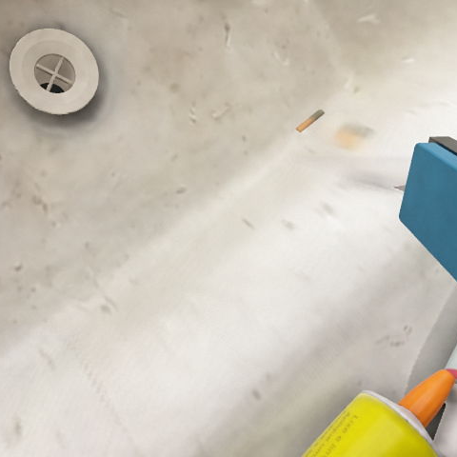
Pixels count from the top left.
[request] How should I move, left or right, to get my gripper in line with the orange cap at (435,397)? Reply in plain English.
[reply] To reach the orange cap at (435,397), the hand has to go right.
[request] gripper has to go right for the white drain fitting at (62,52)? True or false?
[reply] False.
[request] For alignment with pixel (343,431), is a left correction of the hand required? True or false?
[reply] False.
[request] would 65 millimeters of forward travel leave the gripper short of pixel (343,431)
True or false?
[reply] False.
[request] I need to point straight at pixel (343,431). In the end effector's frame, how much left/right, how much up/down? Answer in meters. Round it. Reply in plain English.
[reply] The sideways and vertical offset from the gripper's axis to pixel (343,431) is 0.06 meters right and 0.11 meters down.
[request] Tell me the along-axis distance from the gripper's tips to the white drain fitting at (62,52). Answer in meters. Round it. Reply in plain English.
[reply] Ignoring sideways offset, the white drain fitting at (62,52) is ahead of the fingertips along the approach axis by 0.21 meters.
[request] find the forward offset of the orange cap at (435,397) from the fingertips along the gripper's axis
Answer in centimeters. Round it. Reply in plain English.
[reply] Looking down the gripper's axis, the fingertips are behind the orange cap at (435,397) by 4 centimeters.
